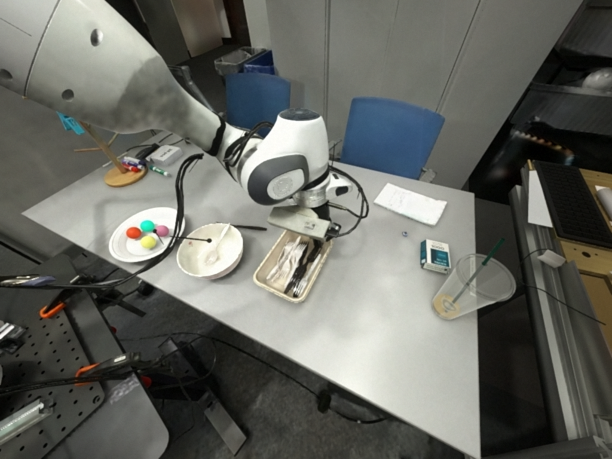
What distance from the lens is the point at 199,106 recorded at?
1.111ft

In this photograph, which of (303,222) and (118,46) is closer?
(118,46)

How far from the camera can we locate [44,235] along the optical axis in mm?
1311

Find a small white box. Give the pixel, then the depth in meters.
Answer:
[168,152], 1.009 meters

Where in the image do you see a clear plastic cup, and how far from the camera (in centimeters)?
(459,305), 46.1 centimeters

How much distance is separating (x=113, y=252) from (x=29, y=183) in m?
1.113

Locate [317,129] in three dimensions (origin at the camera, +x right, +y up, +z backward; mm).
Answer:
(18, 161, -354)

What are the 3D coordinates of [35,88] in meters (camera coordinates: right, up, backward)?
(-0.216, 0.113, -0.175)

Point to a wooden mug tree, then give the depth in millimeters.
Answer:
(112, 178), 920 millimeters

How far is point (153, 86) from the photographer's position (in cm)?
21.8

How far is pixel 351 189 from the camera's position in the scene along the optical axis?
472 mm

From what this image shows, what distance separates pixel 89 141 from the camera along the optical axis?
1.370 metres

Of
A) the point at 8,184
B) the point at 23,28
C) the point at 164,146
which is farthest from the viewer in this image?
the point at 8,184

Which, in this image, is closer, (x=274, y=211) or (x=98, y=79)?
(x=98, y=79)

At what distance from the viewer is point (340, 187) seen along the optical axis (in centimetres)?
45.8

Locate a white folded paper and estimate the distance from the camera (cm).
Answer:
(422, 211), 76.0 cm

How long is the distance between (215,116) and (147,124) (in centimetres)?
14.1

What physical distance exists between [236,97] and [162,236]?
1.154 m

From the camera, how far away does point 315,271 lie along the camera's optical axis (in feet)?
1.888

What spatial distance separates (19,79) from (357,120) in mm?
1149

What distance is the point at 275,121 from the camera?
1411mm
